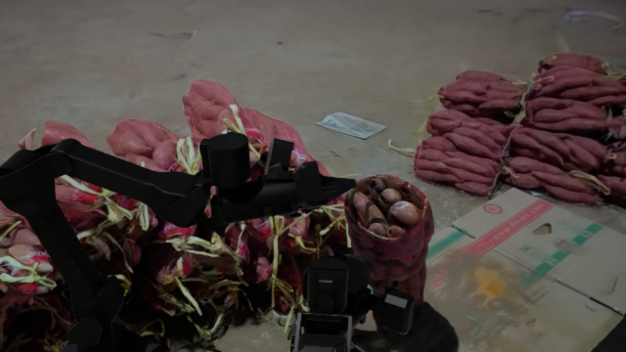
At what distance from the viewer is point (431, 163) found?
2.27 m

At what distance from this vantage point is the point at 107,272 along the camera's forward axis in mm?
1351

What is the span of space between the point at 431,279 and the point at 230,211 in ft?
2.03

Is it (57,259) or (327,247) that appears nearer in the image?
(57,259)

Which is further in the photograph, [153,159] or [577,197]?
[577,197]

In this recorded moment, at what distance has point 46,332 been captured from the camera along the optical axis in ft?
4.19

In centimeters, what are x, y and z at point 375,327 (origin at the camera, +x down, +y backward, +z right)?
(29.7, -118.1, 12.2)

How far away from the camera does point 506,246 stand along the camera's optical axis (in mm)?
1415

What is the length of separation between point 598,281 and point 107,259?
3.482ft

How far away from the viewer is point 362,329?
1177 millimetres

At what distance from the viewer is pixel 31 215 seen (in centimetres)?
90.0

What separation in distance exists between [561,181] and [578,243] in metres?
0.81

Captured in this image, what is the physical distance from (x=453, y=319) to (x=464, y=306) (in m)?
0.05

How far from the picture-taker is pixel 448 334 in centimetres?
116.4

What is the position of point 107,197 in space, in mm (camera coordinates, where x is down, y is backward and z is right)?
(43, -1218, -418)

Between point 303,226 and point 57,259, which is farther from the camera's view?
point 303,226

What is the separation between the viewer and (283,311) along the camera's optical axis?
5.388ft
